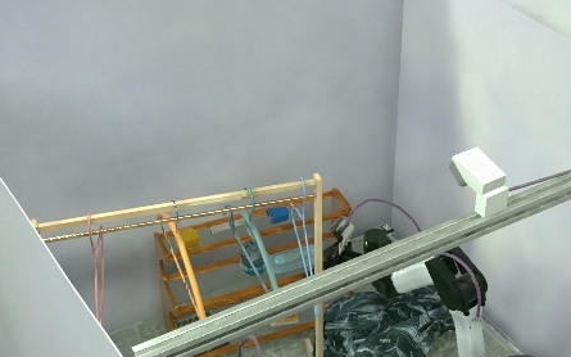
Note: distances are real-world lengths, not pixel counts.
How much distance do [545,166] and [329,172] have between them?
662 millimetres

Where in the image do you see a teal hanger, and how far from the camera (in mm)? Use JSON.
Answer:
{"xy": [261, 247], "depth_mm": 2192}

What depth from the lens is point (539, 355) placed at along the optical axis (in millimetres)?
2619

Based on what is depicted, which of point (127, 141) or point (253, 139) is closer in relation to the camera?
point (127, 141)

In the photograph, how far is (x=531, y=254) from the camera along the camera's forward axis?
8.323 ft

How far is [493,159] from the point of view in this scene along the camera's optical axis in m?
2.56

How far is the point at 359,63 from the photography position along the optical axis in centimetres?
270.2

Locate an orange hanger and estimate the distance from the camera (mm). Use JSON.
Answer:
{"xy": [199, 302], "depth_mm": 2123}

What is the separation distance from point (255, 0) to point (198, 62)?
0.20 meters

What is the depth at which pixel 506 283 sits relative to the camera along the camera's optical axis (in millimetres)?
2655

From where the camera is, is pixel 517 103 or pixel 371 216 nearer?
pixel 517 103

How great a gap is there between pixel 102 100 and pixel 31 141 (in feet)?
0.59

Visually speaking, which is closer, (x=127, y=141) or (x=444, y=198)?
(x=127, y=141)

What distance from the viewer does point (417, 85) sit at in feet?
9.00

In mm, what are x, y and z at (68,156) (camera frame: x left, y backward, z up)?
(494, -2394, 51)

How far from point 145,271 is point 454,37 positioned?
3.214 feet

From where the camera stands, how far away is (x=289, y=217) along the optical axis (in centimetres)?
262.1

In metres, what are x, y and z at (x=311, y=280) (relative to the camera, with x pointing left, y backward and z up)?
(-0.036, -1.467, -0.144)

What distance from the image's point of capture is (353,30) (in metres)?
2.63
